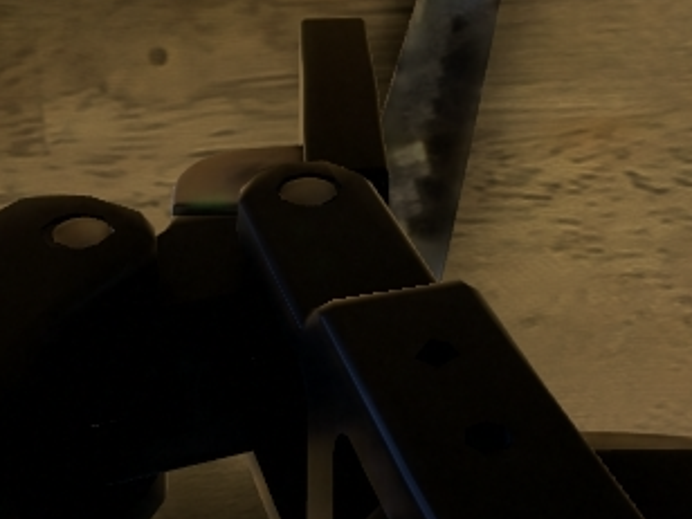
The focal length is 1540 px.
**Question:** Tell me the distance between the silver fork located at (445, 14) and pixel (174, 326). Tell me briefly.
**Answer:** Straight line: 12.1 centimeters.

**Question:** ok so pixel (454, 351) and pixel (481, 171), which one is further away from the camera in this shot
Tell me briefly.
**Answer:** Pixel (481, 171), by depth.

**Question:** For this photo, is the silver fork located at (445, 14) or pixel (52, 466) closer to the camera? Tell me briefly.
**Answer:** Should be pixel (52, 466).

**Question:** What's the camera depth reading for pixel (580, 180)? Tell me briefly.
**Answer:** About 25.8 centimeters.

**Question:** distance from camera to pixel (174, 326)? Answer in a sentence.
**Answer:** It's about 12.0 centimeters away.

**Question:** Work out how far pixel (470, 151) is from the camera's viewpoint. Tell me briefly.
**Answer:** Approximately 25.4 centimeters.

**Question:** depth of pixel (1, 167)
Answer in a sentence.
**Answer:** It's roughly 25.1 centimeters from the lens.

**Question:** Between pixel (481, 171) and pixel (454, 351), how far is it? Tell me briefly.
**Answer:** 15.9 centimeters or so.

